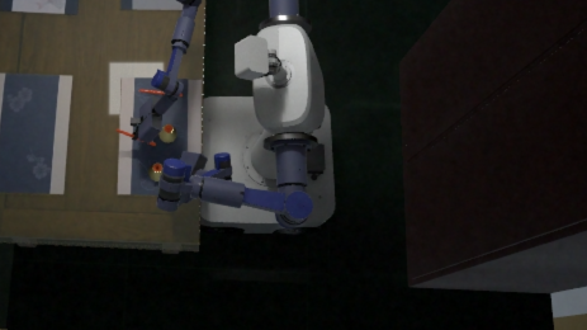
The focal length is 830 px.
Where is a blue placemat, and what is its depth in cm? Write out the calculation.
Pixel: (27, 149)
Opposite edges: (21, 192), (30, 73)
Size in the image = √((30 − 21)² + (192 − 73)²) = 119 px
Real size ≈ 45.2 cm
Depth = focal length × real size / size in the image = 830 × 45.2 / 119 = 315.3 cm
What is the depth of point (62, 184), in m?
2.995
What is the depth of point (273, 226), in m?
3.504
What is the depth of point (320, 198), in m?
3.468
